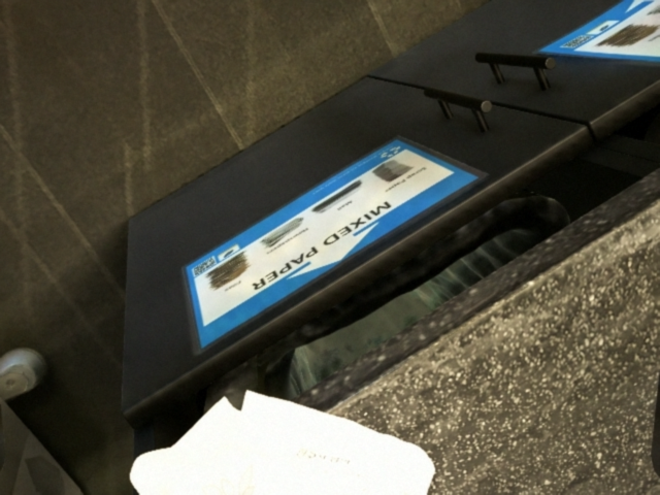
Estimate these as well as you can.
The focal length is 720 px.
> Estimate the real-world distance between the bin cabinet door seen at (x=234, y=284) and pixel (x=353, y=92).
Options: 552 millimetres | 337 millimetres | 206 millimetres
552 millimetres
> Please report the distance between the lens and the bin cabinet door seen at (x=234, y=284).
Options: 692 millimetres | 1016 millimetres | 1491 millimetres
692 millimetres
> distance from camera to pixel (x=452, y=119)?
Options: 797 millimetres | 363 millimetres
797 millimetres
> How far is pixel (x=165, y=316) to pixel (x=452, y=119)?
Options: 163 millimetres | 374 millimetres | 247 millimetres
374 millimetres
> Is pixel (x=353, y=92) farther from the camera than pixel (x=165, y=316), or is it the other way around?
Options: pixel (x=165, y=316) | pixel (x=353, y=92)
pixel (x=353, y=92)
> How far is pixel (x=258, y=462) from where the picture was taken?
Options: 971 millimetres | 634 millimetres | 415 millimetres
415 millimetres
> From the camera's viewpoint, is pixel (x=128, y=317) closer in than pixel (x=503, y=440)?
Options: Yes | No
No
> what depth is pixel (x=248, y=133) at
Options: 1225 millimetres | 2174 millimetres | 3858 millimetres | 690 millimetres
1225 millimetres
